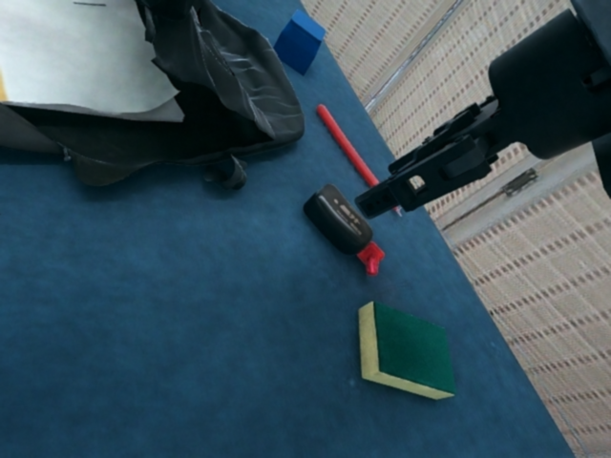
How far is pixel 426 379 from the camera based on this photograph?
1.029ft

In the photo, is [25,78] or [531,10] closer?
[25,78]

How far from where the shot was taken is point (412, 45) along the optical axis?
29.05 inches

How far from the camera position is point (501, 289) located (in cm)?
56.4

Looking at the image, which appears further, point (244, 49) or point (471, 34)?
point (471, 34)

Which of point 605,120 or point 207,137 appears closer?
point 605,120

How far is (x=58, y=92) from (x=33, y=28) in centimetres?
8.5

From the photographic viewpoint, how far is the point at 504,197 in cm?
49.6

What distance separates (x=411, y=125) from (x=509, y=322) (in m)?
0.420

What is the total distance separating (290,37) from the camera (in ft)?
1.703

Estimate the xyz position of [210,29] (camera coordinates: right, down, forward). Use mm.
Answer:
(-131, -275, 463)

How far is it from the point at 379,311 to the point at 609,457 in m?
0.618

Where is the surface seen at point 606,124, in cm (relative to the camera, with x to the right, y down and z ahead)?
(16.4, -5.7, 18.3)

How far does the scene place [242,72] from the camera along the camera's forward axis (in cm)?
43.4

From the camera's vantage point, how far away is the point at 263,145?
367mm

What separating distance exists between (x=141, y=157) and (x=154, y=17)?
0.448 feet

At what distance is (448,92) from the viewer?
642 mm
